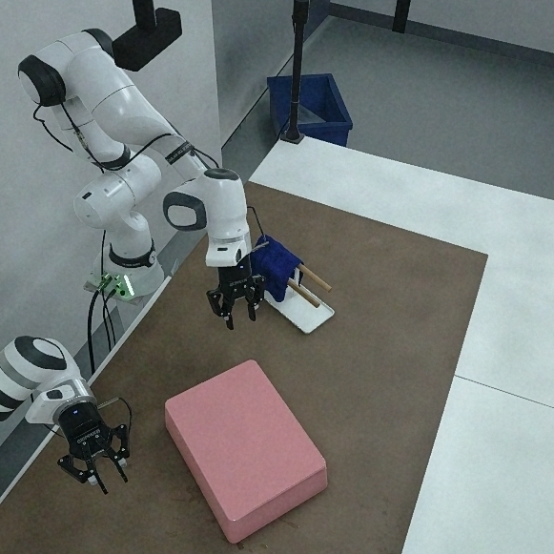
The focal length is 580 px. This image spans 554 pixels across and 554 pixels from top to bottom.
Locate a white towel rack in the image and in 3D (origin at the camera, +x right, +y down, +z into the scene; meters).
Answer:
[311, 309], at (0.093, 0.088, 1.555)

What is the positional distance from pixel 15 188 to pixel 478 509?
1533 mm

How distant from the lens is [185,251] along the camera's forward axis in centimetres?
275.0

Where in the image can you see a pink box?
[262, 441]

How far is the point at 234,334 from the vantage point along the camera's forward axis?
1498mm

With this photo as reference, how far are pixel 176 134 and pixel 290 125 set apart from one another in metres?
0.85

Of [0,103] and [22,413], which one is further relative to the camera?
[22,413]

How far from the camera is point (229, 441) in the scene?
1.19 meters

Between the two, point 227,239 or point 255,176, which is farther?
point 255,176

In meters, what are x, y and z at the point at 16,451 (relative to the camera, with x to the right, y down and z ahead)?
(-0.925, 0.621, 2.066)

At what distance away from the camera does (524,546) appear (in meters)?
1.15

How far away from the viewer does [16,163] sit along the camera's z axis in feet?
5.73

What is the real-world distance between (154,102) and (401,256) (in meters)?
1.21

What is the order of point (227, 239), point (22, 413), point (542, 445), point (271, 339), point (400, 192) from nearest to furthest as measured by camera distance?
point (227, 239), point (542, 445), point (271, 339), point (400, 192), point (22, 413)

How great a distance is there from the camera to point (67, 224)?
204.7cm

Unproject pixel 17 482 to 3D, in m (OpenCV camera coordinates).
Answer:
(-0.549, 0.435, 1.227)

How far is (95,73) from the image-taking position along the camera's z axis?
1.18 m

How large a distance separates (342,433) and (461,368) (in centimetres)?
36.4

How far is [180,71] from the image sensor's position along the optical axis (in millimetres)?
2420
